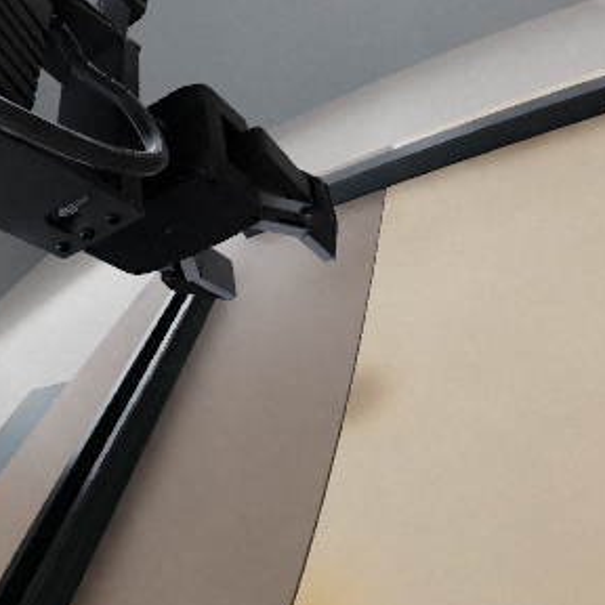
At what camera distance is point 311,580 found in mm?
183

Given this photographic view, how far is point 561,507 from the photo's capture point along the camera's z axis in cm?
16.1

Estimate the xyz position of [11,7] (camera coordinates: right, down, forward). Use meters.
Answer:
(-0.093, -0.100, 0.134)

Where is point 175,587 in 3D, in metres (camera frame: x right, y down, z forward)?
(-0.053, 0.129, 0.205)

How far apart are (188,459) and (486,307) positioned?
18.8 cm

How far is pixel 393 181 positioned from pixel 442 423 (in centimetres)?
31.2

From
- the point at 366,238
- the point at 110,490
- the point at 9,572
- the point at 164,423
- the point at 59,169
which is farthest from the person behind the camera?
the point at 366,238

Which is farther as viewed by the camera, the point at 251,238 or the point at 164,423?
the point at 251,238

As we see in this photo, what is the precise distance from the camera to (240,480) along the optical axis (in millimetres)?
252

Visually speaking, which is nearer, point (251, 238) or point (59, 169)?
point (59, 169)

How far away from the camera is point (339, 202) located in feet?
1.681

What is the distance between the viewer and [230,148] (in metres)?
0.219

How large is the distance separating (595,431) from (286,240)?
1.199 ft

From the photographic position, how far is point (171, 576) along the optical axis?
0.212 metres

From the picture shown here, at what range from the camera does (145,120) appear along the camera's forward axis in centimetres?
17.1

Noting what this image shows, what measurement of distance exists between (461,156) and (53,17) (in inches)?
14.82

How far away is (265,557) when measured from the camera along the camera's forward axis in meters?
0.202

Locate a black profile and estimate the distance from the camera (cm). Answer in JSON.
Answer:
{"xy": [393, 160], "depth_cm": 47.5}
